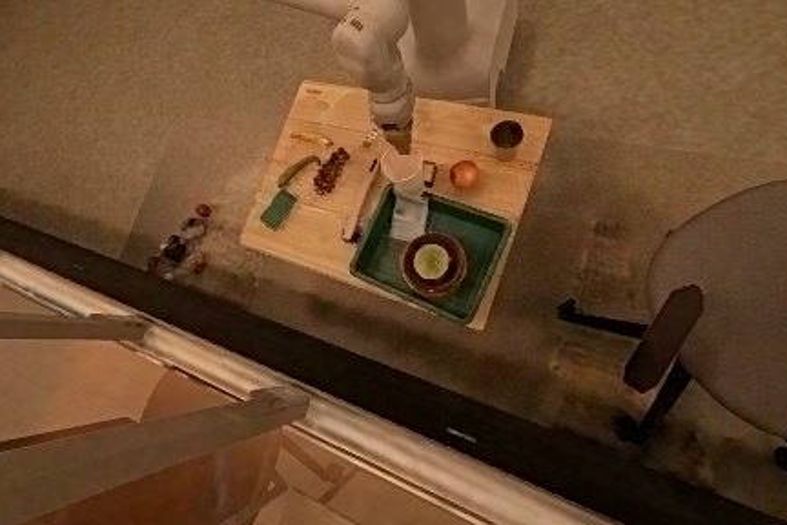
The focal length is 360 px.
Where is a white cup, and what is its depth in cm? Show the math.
Position in the image: (407, 181)
Opposite edges: (388, 149), (424, 185)
Apparent size = sqrt((424 - 388)^2 + (185 - 149)^2) = 51 px
Actual size ≈ 11.6 cm
Distance from the camera = focal length * actual size / apparent size = 360 * 11.6 / 51 = 81.9 cm
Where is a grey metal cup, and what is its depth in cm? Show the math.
Position in the image: (500, 133)
Opposite edges: (507, 120), (507, 162)
Apparent size = 162 - 120 = 42 px
Actual size ≈ 10.0 cm
Distance from the camera = focal length * actual size / apparent size = 360 * 10.0 / 42 = 85.7 cm
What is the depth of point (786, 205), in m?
0.695
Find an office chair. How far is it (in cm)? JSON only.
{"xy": [729, 277], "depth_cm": 69.6}
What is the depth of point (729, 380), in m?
0.663
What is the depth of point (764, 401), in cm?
64.3
